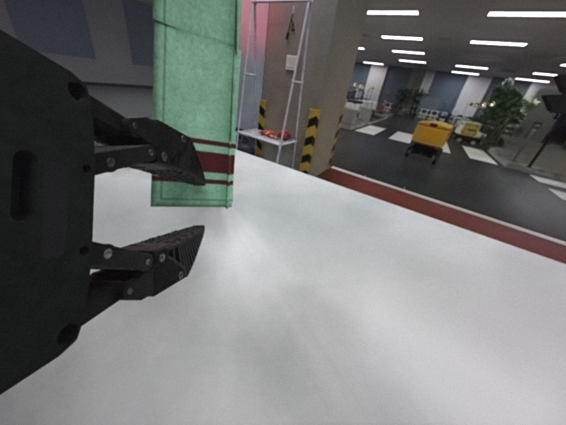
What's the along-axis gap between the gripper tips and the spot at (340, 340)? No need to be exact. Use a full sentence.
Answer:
Counting only the direction the gripper points, the spot at (340, 340) is ahead of the jaw tips by 3 cm.
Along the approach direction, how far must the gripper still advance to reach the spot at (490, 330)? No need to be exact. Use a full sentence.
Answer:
The forward distance from the fingertips along the gripper's pointing direction to the spot at (490, 330) is 8 cm.
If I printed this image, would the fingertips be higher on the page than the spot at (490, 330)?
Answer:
Yes.
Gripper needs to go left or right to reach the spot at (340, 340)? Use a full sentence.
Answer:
Horizontally, the spot at (340, 340) is offset from the gripper to the right.
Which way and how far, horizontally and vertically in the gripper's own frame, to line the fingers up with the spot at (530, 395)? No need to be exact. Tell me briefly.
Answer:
Move 30 cm right and 17 cm down.
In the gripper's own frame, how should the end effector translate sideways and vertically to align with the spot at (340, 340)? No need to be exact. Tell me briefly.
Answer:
Move 13 cm right and 13 cm down.
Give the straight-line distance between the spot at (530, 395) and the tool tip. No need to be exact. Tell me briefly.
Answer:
The spot at (530, 395) sits 35 cm from the gripper's fingertips.
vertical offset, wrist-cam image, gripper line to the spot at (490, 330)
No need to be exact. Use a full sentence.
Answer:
Relative to where the jaws point in the wrist view, the spot at (490, 330) is 14 cm down.
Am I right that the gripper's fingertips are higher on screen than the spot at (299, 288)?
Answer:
Yes.
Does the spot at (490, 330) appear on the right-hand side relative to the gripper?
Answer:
Yes
